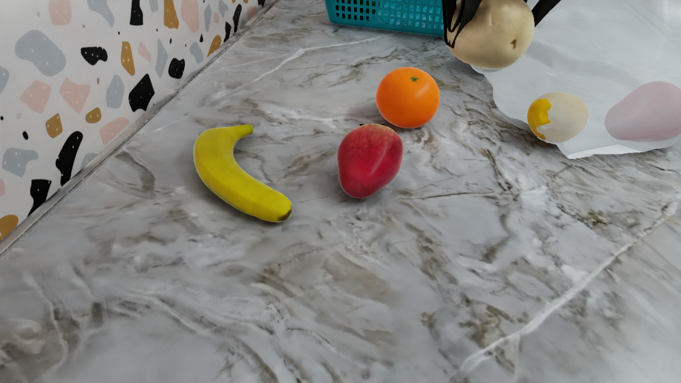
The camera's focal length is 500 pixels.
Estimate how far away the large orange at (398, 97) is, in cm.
54.7
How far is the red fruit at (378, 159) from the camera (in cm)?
45.4
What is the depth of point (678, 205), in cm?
45.9
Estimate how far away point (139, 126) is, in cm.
57.7
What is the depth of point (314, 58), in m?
0.74
